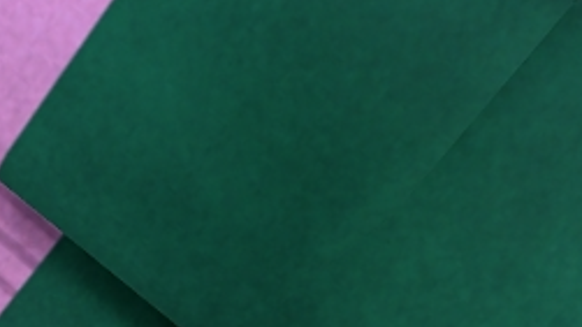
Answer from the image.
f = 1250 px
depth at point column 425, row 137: 7.7 inches
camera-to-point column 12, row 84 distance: 8.1 inches
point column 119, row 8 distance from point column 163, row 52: 0.4 inches
